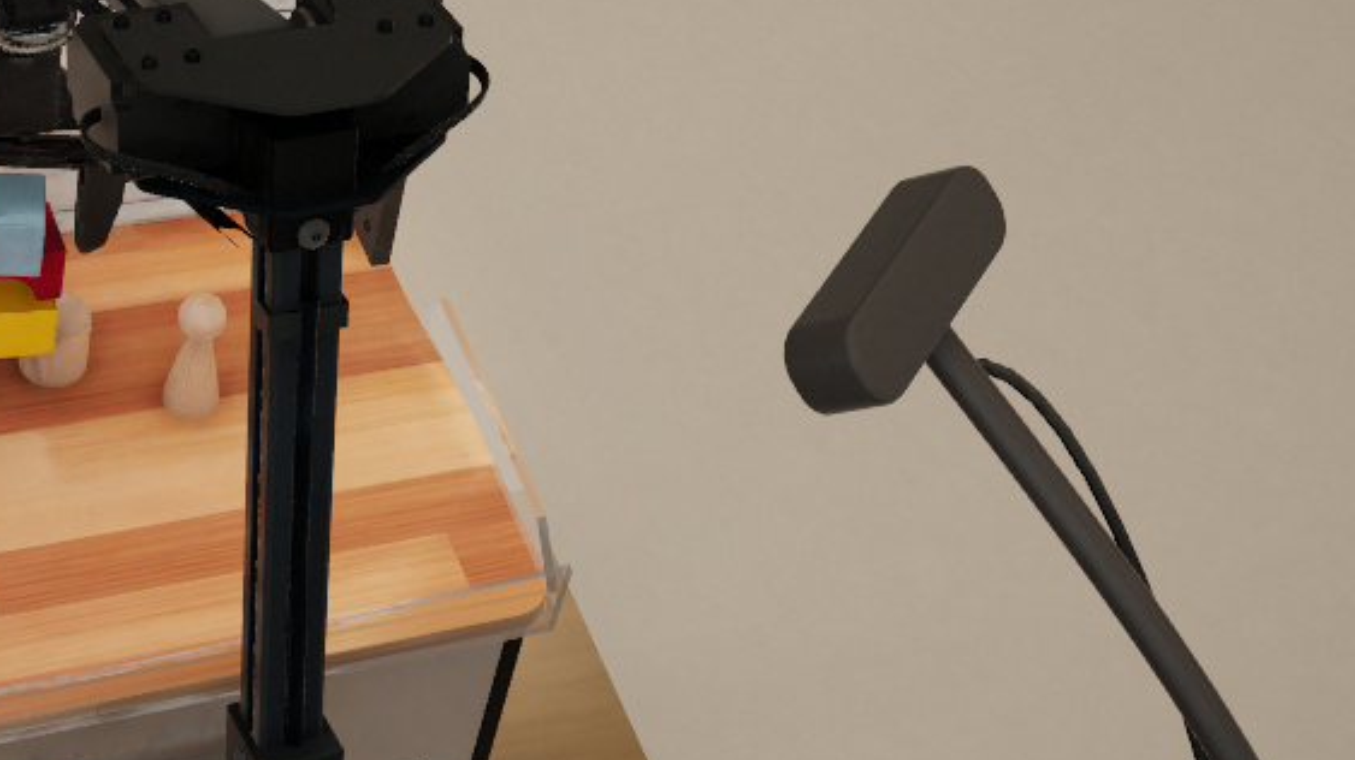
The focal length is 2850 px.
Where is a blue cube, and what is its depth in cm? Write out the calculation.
Position in the image: (6, 217)
Edge pixels: (7, 173), (7, 275)
Span in pixels = 275 − 173 = 102 px
True span ≈ 4.1 cm
Distance from the camera = focal length × true span / span in pixels = 2850 × 4.1 / 102 = 114.6 cm
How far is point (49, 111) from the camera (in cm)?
108.2
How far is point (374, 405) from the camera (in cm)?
123.0
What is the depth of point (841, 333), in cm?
75.5
